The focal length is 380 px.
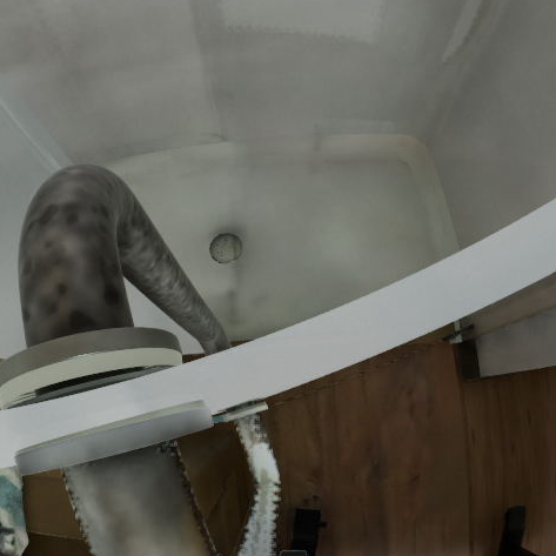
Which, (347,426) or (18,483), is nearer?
(18,483)

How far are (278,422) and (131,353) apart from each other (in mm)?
1168

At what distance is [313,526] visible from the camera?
0.944m

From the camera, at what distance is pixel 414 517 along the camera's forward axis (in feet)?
3.361

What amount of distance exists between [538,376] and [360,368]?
0.723 metres

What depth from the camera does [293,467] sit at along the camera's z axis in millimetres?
1082

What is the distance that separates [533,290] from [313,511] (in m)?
0.859

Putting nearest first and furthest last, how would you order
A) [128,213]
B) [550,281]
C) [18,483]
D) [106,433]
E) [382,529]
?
1. [106,433]
2. [128,213]
3. [18,483]
4. [550,281]
5. [382,529]

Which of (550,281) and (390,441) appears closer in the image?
(550,281)

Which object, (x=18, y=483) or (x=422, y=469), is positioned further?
(x=422, y=469)

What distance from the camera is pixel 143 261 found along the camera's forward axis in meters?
0.106

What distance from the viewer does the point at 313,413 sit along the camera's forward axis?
3.723 ft

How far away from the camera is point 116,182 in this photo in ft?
0.248

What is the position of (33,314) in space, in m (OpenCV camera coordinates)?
(-0.035, 0.005, 0.046)

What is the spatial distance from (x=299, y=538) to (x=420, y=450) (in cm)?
48.2

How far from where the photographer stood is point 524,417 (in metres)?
1.120

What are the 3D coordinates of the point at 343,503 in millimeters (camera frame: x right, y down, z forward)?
(215, 710, 1045)

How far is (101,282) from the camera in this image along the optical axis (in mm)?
52

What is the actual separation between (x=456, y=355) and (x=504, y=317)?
31.6cm

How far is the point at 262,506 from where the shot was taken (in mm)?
141

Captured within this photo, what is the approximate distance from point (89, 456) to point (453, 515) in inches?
55.24

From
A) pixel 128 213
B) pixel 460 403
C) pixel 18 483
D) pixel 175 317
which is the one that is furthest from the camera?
pixel 460 403

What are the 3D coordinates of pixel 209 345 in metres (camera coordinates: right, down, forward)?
(-0.042, 0.041, 0.228)
